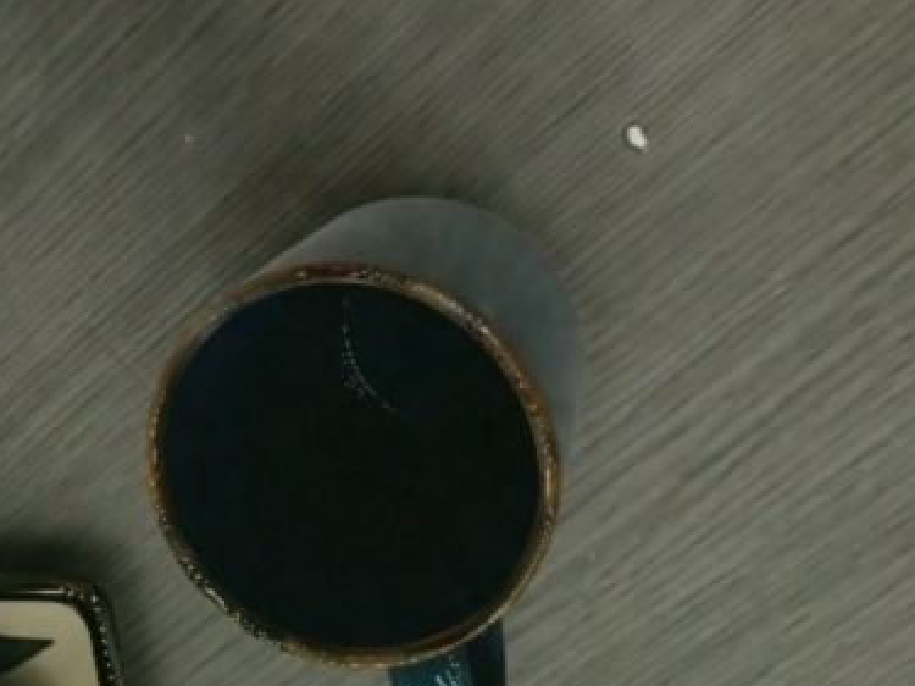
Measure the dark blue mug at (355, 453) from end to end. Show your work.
Physical size ~ 8.0 cm
Endpoints: (300, 657), (426, 197)
Size in the image = sqrt((426 - 300)**2 + (657 - 197)**2) = 477 px
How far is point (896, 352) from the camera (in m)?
0.24
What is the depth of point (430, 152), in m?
0.25
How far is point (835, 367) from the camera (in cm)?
24.0
